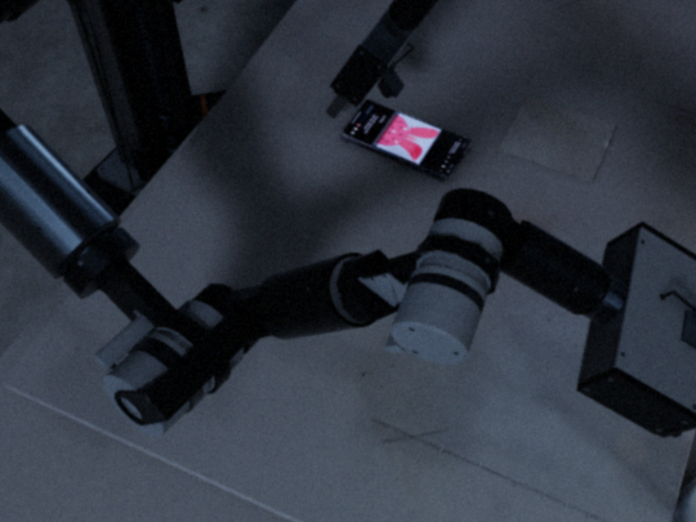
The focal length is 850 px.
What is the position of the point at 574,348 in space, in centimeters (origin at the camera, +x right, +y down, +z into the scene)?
(26.7, 10.4, 100.6)

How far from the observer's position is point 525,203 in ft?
3.692

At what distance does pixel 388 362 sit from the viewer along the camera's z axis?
994 millimetres

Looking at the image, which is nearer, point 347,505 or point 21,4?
point 21,4

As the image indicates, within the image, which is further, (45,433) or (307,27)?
(307,27)

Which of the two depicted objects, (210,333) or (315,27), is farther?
(315,27)

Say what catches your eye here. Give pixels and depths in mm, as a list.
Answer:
- black phone (405, 148): 1158 mm

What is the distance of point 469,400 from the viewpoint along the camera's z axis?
96.8cm

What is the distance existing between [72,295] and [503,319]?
525 millimetres

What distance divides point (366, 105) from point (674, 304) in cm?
64.5

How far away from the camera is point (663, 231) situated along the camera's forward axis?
3.614 feet

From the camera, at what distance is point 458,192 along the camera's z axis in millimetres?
615

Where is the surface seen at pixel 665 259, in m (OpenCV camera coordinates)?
(0.249, -0.001, 0.668)

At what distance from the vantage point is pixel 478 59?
1.274 metres

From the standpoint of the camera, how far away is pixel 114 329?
1.015m

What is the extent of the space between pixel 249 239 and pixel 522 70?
1.616 ft

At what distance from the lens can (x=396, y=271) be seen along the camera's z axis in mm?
635

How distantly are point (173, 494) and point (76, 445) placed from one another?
0.129m
